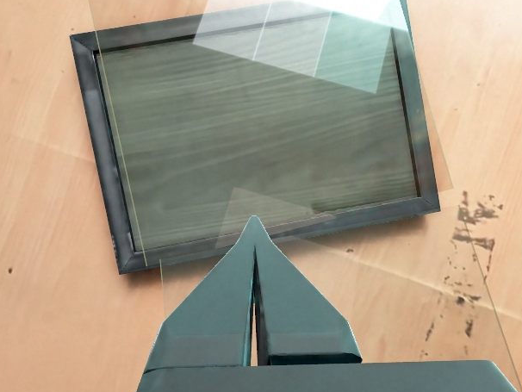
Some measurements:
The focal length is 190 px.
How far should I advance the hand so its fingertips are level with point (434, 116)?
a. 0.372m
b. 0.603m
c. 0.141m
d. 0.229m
c

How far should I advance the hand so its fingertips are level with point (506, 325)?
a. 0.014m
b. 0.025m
a

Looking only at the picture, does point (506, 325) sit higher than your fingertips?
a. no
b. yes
a

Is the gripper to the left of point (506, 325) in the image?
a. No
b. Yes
b

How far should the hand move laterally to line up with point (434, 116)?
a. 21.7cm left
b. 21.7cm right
b

